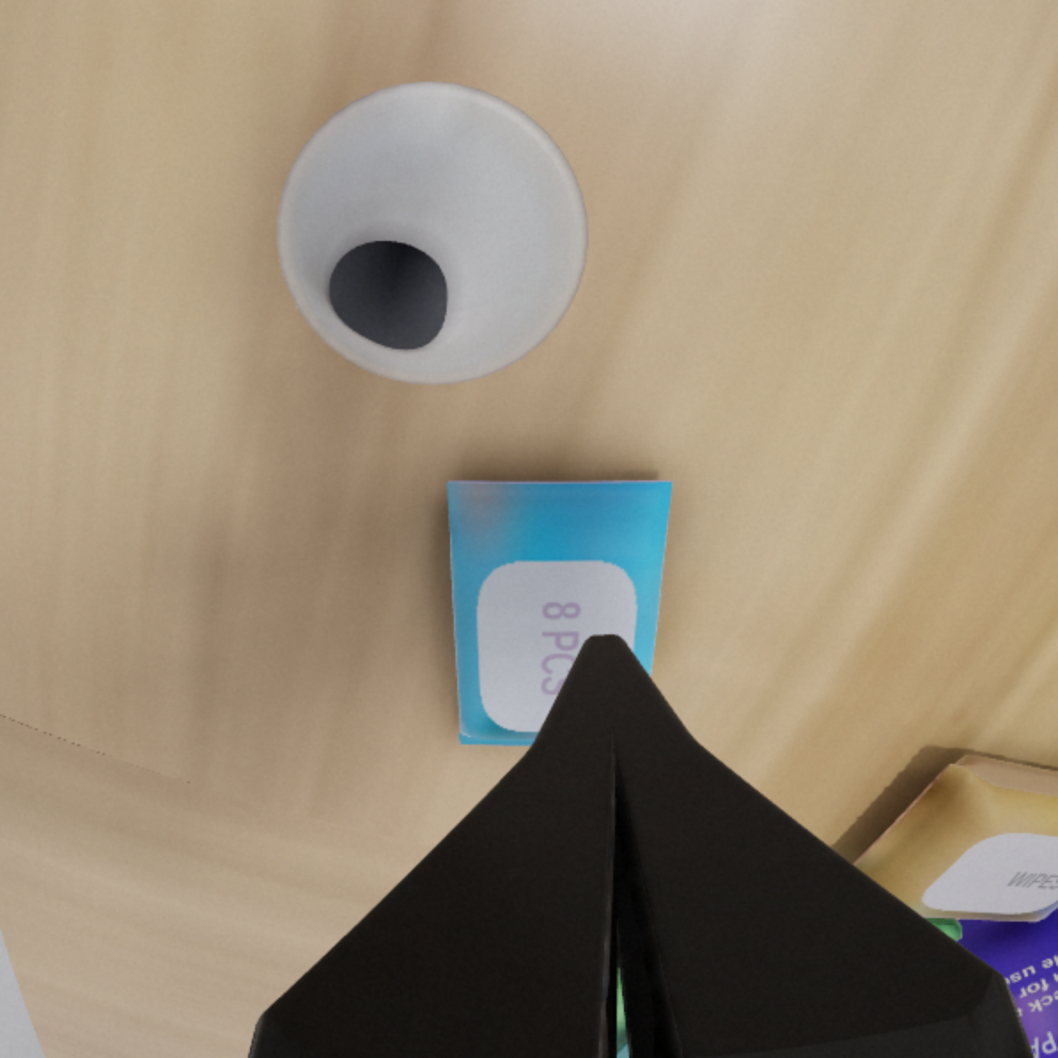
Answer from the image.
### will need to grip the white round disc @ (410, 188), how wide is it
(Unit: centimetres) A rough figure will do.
It measures about 7 cm.

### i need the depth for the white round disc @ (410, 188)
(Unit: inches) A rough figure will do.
Maybe 7 in.

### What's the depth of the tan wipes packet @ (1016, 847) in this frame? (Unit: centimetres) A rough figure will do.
26 cm or so.

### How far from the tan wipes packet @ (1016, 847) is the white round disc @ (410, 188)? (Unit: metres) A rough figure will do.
Around 0.29 m, point to point.

